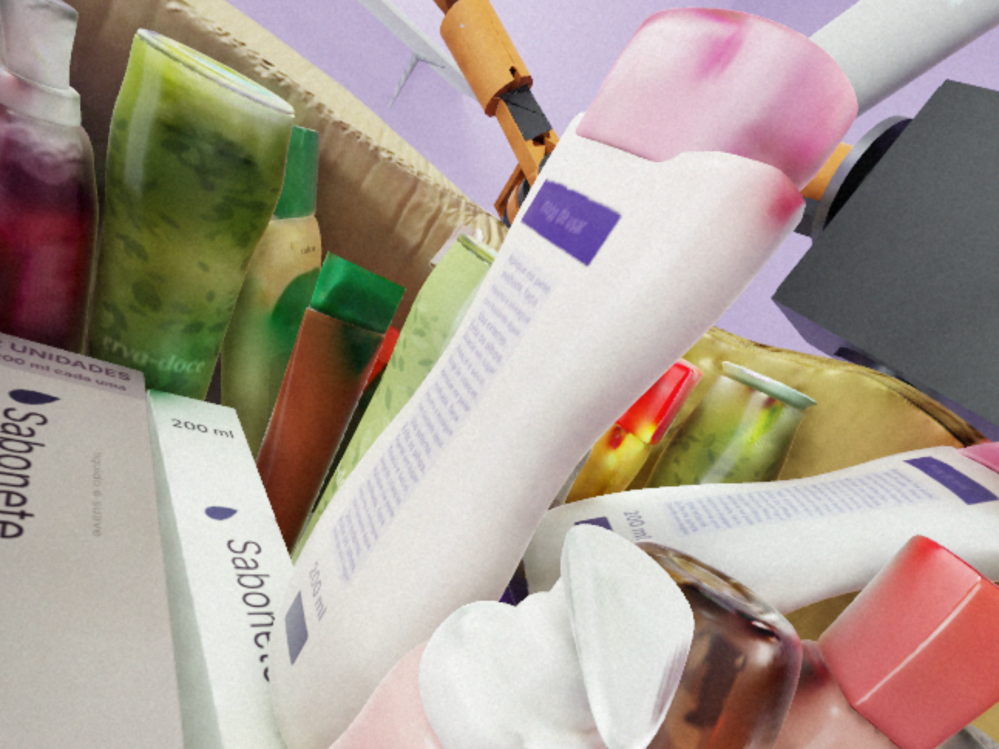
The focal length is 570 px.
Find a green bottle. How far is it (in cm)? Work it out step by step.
Position in the image: (178, 283)
Edges: (135, 368), (222, 63)
Span in pixels = sqrt((222 - 135)^2 + (368 - 63)^2) = 317 px
Real span: about 11.8 cm
Depth = focal length * real span / span in pixels = 570 * 11.8 / 317 = 21.2 cm
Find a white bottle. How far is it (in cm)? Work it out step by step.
Position in the image: (474, 488)
Edges: (283, 738), (787, 28)
Span in pixels = sqrt((787 - 283)^2 + (738 - 28)^2) = 871 px
Real span: about 17.5 cm
Depth = focal length * real span / span in pixels = 570 * 17.5 / 871 = 11.5 cm
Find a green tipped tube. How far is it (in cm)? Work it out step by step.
Position in the image: (345, 328)
Edges: (279, 391), (350, 420)
Span in pixels = sqrt((350 - 279)^2 + (420 - 391)^2) = 77 px
Real span: about 3.5 cm
Depth = focal length * real span / span in pixels = 570 * 3.5 / 77 = 25.9 cm
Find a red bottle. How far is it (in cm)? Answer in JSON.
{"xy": [20, 288], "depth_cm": 20.1}
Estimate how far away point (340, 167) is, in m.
0.29
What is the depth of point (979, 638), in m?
0.11
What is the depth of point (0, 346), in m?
0.20
